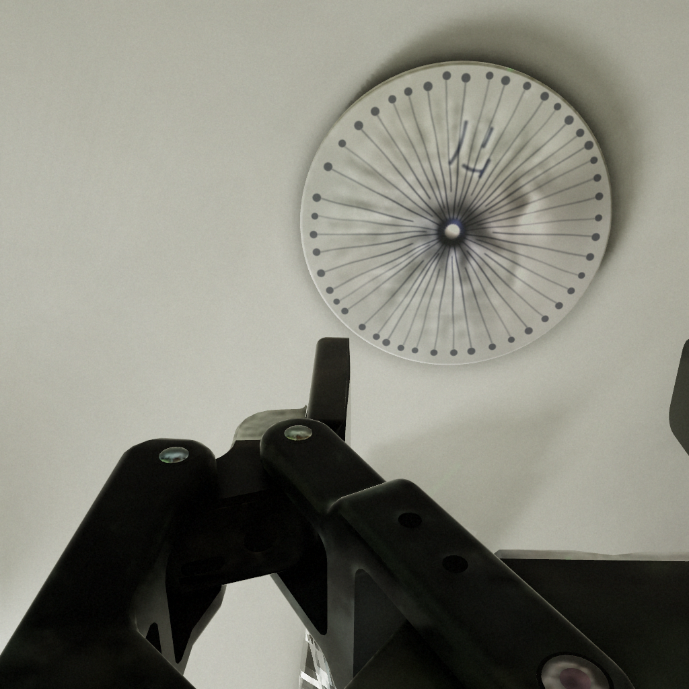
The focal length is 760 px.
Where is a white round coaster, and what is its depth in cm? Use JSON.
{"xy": [437, 227], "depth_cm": 25.2}
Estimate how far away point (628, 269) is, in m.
0.265
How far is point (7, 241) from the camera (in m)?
0.268
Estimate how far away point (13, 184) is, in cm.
25.9
